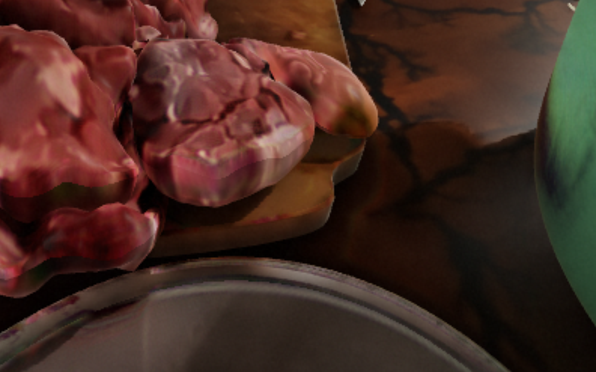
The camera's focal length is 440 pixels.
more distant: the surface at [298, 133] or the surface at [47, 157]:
the surface at [298, 133]
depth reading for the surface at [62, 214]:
139 millimetres
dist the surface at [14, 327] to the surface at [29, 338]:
8 millimetres
